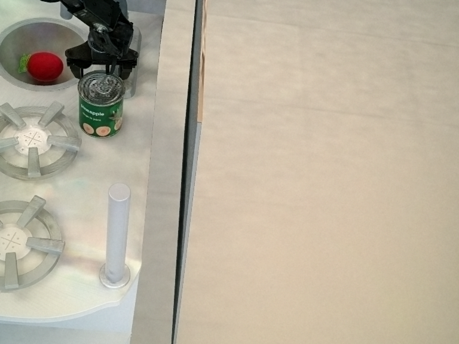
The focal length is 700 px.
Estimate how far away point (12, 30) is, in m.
1.148
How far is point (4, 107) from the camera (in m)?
1.027
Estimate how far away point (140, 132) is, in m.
1.074
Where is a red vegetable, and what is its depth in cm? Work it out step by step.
Pixel: (36, 65)
Edges: (20, 60), (62, 71)
Apparent span = √((62 − 20)² + (71 − 60)²) = 43 px
Physical span ≈ 6.8 cm
Distance from the camera = focal length × physical span / apparent span = 700 × 6.8 / 43 = 110.7 cm
